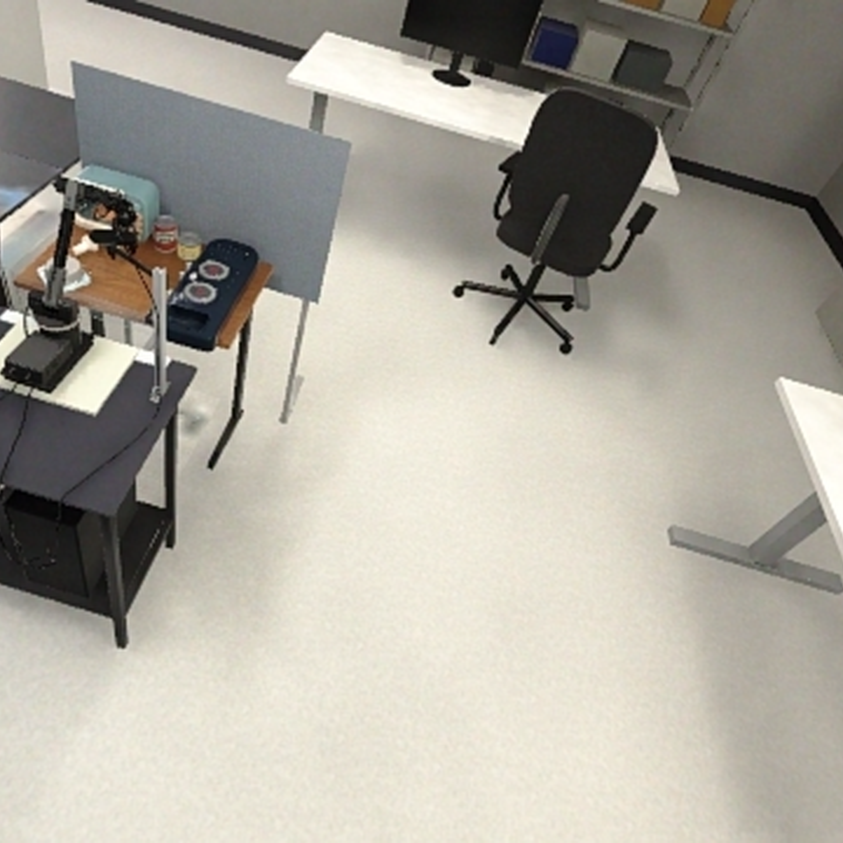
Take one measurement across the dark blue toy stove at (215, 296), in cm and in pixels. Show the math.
Real size ≈ 17.8 cm
Opposite edges: (180, 277), (236, 308)
Size in pixels = √((236 - 180)² + (308 - 277)²) = 64 px
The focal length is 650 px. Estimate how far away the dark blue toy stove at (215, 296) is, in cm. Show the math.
Depth = focal length · real size / size in pixels = 650 · 17.8 / 64 = 180.8 cm
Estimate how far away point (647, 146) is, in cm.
227.7
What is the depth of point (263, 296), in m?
2.975
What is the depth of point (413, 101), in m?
2.960
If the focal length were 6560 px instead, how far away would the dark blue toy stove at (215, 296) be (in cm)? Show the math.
Depth = focal length · real size / size in pixels = 6560 · 17.8 / 64 = 1824.5 cm
